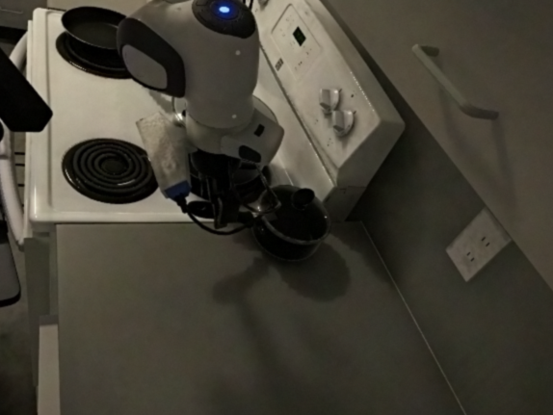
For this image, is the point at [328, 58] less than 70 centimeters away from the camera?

No.

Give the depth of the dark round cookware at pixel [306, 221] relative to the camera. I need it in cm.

86.7

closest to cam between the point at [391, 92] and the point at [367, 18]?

point at [367, 18]

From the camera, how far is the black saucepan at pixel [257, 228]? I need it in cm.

88.3

